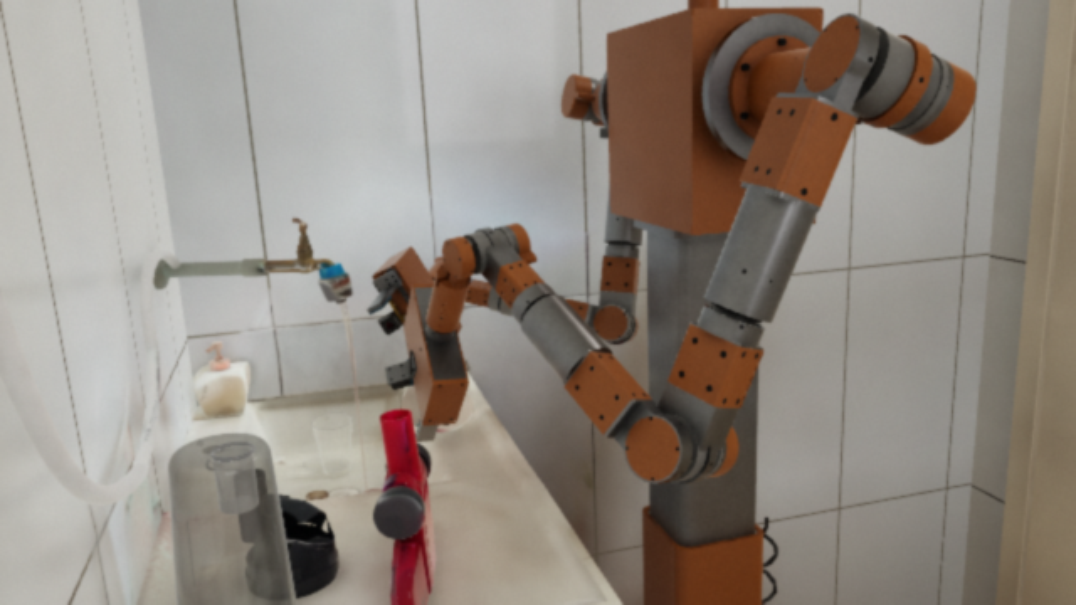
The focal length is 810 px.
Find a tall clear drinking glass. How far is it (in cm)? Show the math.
Location: (335, 429)
Opposite edges: (329, 413), (344, 473)
Apparent size = sqrt((344 - 329)**2 + (473 - 413)**2) = 62 px
Actual size ~ 11.1 cm
Distance = focal length * actual size / apparent size = 810 * 11.1 / 62 = 145.0 cm
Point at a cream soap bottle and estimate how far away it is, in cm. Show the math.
Location: (226, 400)
Opposite edges: (195, 392), (248, 387)
Apparent size = sqrt((248 - 195)**2 + (392 - 387)**2) = 53 px
Actual size ~ 8.8 cm
Distance = focal length * actual size / apparent size = 810 * 8.8 / 53 = 134.5 cm
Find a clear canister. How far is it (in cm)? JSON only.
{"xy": [216, 474], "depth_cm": 73.4}
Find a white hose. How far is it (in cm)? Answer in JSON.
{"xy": [58, 454], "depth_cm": 49.1}
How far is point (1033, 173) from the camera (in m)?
1.763
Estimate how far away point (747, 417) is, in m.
1.131
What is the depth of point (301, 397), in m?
1.555
